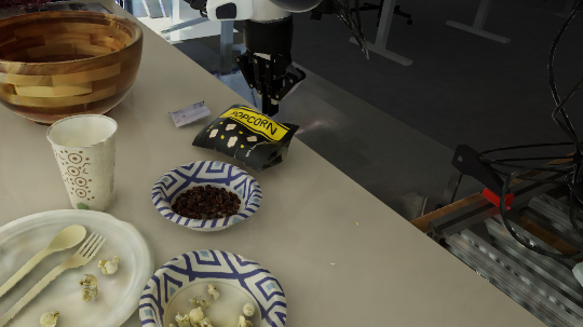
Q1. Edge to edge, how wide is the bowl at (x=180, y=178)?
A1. 14.7 centimeters

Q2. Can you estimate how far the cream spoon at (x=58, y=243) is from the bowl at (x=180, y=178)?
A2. 18.7 centimeters

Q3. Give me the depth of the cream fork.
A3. 50.1 centimeters

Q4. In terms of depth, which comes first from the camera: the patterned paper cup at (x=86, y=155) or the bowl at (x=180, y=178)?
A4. The patterned paper cup

